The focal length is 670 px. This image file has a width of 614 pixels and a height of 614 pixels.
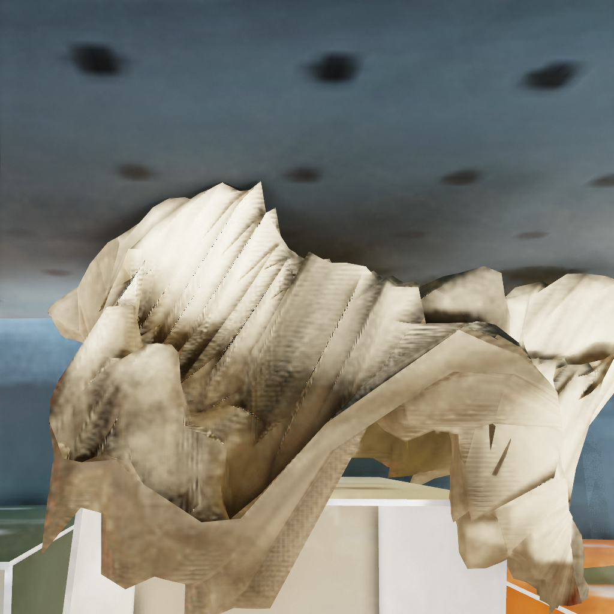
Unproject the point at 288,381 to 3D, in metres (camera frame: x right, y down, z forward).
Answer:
(-0.003, 0.010, 0.090)

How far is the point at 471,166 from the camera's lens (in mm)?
100

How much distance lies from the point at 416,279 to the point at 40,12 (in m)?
0.12

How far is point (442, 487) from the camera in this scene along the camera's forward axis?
0.21 meters

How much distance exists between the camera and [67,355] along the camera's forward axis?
7.96 inches

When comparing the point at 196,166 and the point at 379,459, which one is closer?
the point at 196,166

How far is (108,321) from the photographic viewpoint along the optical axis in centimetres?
8.2

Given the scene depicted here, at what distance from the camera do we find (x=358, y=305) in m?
0.08

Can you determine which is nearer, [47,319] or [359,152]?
[359,152]

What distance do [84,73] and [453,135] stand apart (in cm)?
4.7

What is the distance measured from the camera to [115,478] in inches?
3.10

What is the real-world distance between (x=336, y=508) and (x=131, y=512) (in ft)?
0.42

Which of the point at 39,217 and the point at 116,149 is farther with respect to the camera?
the point at 39,217

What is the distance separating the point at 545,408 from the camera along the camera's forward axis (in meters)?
0.09

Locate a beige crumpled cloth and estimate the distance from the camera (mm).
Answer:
[297,366], 89 mm

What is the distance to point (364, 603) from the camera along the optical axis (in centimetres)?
19.6

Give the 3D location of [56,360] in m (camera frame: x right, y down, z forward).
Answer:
(-0.075, 0.016, 0.201)
